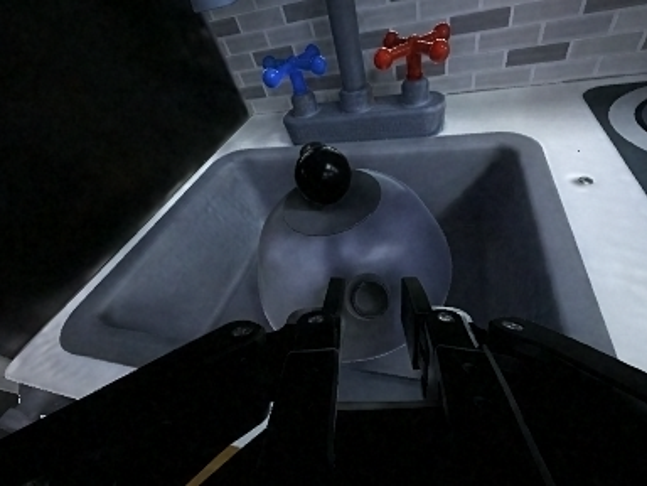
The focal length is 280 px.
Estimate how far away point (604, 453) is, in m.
0.062
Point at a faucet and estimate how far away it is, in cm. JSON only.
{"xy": [347, 39], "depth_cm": 18.6}
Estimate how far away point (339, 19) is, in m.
0.178
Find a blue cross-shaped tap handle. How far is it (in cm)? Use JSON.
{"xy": [287, 64], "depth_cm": 20.7}
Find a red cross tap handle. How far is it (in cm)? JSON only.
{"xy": [393, 53], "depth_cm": 18.1}
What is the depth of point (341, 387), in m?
0.105
